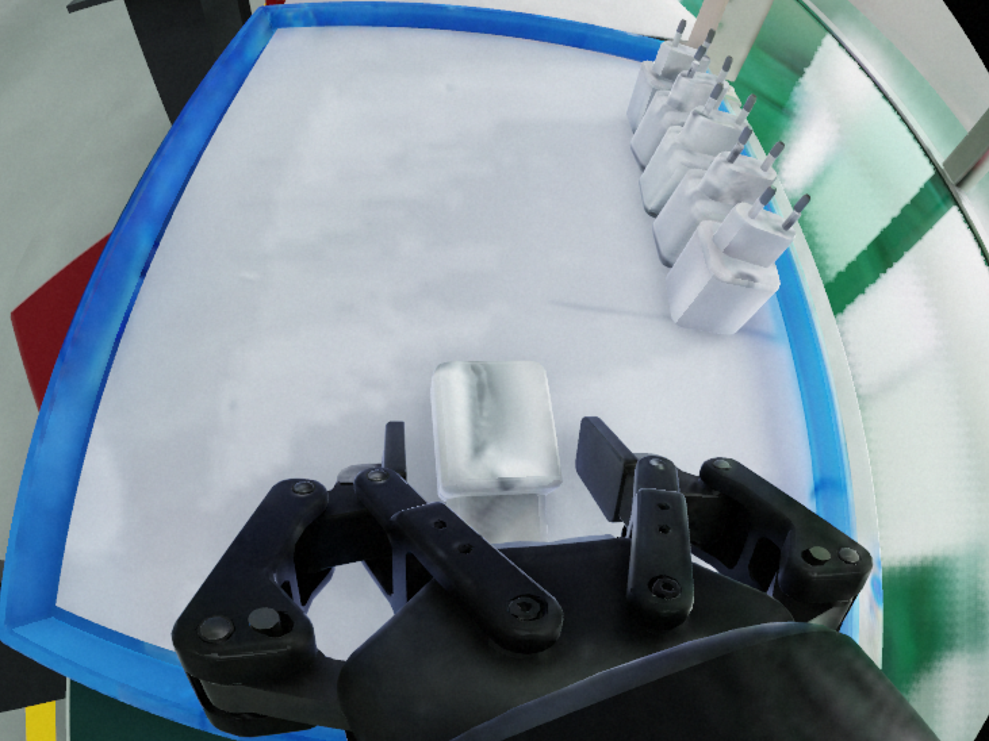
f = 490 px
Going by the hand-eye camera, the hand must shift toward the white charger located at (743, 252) up.
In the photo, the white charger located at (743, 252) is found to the right of the gripper.
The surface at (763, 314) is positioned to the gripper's right.
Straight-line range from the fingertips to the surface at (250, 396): 9.5 cm.
